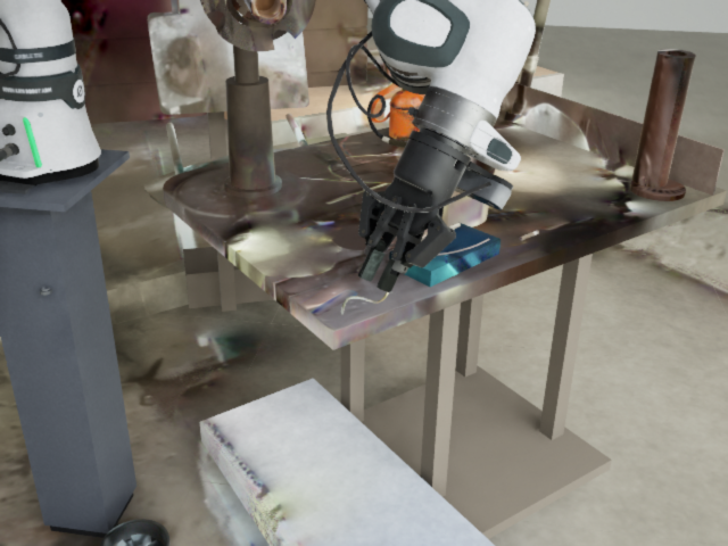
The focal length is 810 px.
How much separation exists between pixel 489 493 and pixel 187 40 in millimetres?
1191

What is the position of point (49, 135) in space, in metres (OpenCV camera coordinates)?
(-0.466, -0.203, 1.205)

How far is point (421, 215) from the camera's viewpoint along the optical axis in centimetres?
93.6

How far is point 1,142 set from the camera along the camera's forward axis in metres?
1.22

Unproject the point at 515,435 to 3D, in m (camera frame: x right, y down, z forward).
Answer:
(0.316, 0.337, 1.693)

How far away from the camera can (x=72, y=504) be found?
1536 mm

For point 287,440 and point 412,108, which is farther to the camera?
point 287,440

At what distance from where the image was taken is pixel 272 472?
4.954 ft

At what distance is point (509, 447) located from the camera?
1.66m

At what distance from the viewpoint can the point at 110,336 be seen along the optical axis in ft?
4.89

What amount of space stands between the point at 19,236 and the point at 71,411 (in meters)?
0.34

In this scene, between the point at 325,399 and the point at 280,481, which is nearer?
the point at 280,481

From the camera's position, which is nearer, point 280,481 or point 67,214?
point 67,214

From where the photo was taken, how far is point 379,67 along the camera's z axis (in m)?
1.02

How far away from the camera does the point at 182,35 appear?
185.6 cm

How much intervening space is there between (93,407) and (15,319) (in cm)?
21.4

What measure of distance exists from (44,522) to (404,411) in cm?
75.1
